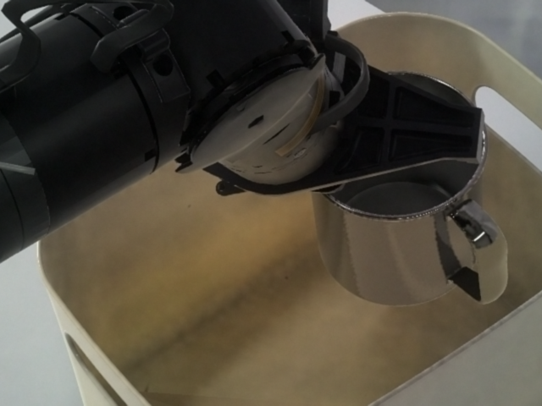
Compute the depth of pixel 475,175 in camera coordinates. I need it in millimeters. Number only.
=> 736
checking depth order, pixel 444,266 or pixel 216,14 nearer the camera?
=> pixel 216,14
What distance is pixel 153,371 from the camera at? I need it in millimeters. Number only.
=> 855
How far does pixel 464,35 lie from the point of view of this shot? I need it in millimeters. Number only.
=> 813
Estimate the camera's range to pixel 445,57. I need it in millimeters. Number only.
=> 828
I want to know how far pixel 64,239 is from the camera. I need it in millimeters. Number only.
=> 761
